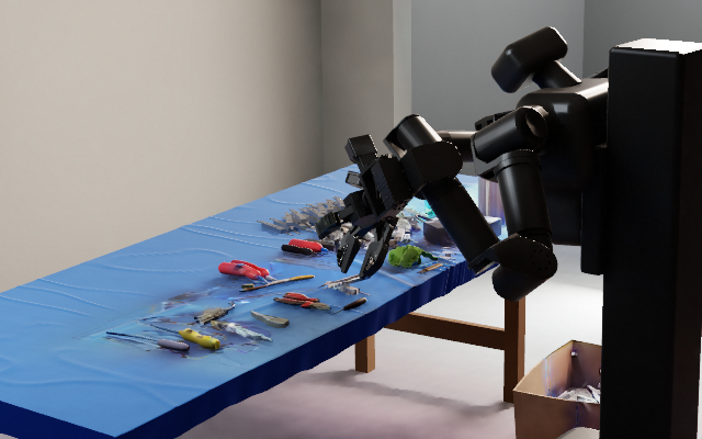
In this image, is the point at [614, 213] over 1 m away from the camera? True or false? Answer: True.
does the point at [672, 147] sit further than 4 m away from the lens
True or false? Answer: False.
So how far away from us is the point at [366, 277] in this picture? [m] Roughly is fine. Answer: 3.6 m.
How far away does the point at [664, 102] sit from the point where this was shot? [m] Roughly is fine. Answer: 3.1 m.
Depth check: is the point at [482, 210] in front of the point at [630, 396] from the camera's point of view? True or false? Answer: False.
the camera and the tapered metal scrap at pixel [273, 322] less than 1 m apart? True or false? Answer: False.
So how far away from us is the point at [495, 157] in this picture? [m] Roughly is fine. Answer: 3.2 m.
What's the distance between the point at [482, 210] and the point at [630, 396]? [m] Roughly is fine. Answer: 0.9 m.
